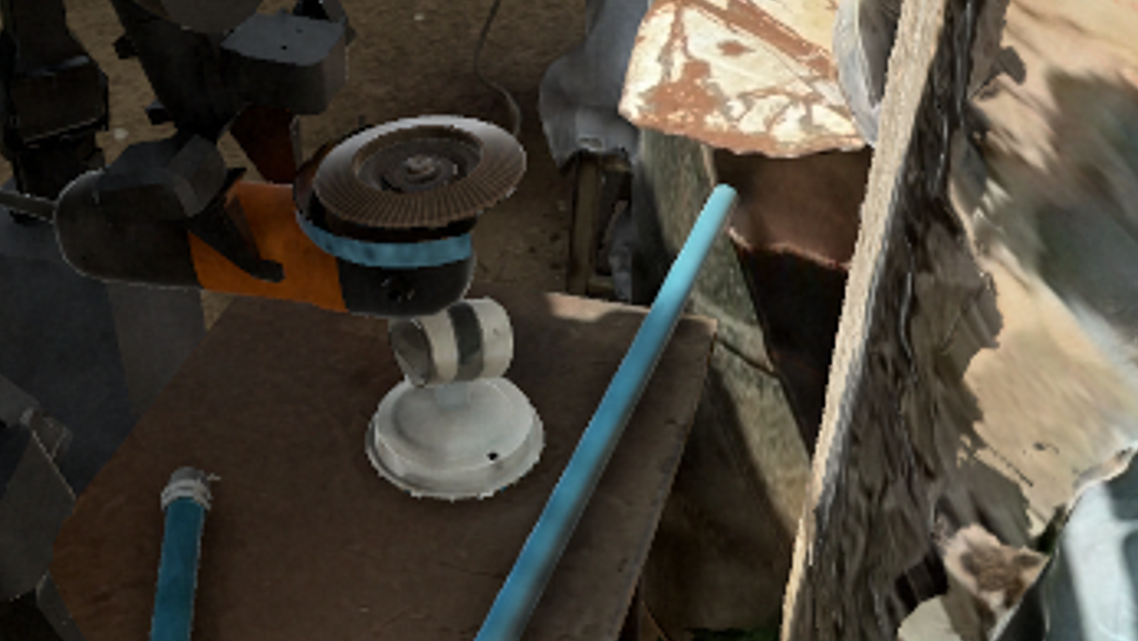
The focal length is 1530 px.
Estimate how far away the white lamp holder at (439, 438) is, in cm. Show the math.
True size ≈ 9.8 cm
Opposite edges: (369, 427), (515, 387)
Apparent size = √((515 - 369)² + (427 - 387)²) = 151 px
Distance from the camera = focal length · true size / apparent size = 1530 · 9.8 / 151 = 99.3 cm
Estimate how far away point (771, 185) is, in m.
1.288
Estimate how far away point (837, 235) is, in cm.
127.0
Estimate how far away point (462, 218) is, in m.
0.774
